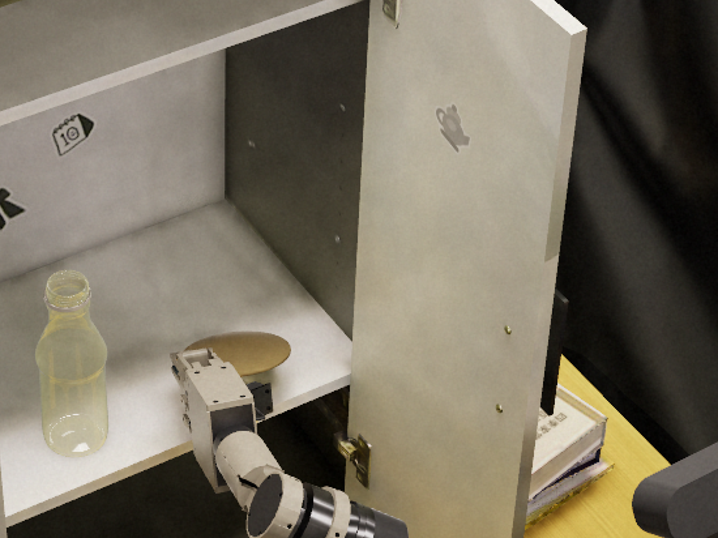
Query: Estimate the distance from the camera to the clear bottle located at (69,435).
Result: Around 2.26 metres.
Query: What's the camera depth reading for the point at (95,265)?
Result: Around 2.47 metres.
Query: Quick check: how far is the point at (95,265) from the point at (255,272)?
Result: Around 0.15 metres.
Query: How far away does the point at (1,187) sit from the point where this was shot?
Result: Around 2.37 metres.
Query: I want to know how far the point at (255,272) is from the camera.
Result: Around 2.47 metres.
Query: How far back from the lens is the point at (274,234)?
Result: Around 2.47 metres.
